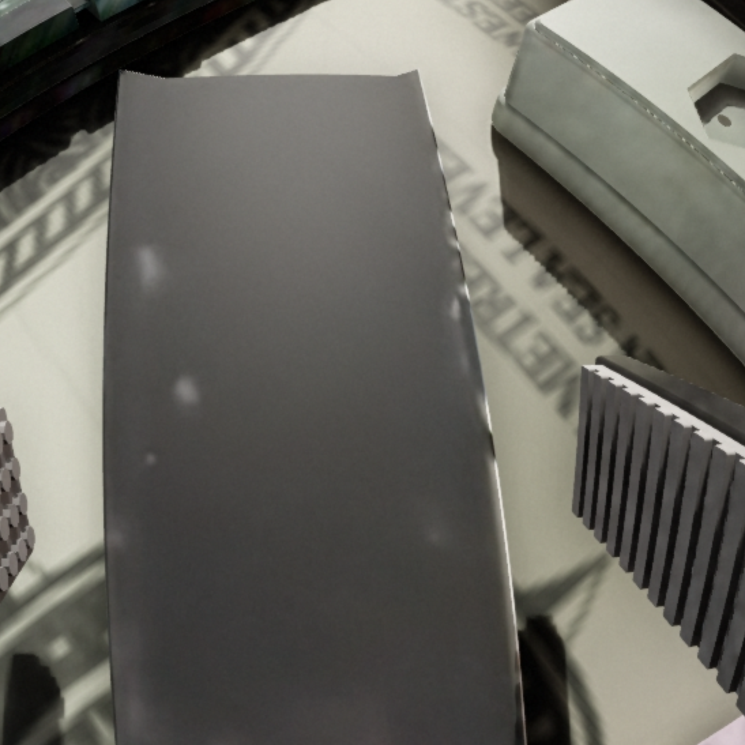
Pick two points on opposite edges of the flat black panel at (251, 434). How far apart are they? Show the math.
Real span ≈ 6.7 cm
Edges: (102, 445), (490, 419)
Span in pixels = sqrt((490 - 102)^2 + (445 - 419)^2) = 389 px
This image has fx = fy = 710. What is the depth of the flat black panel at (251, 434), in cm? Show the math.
Distance from the camera = focal length * real span / span in pixels = 710 * 6.7 / 389 = 12.2 cm
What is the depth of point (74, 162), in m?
0.142
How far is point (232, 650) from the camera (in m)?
0.111
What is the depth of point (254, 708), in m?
0.109
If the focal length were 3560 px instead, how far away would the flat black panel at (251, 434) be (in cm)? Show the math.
Distance from the camera = focal length * real span / span in pixels = 3560 * 6.7 / 389 = 61.3 cm
